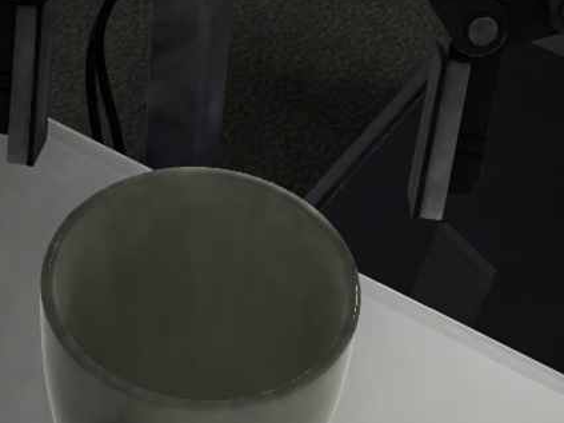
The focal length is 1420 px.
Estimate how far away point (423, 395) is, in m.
0.425
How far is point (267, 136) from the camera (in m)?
1.806
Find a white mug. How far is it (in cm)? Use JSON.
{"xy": [148, 268], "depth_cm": 35.5}
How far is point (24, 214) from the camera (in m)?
0.464
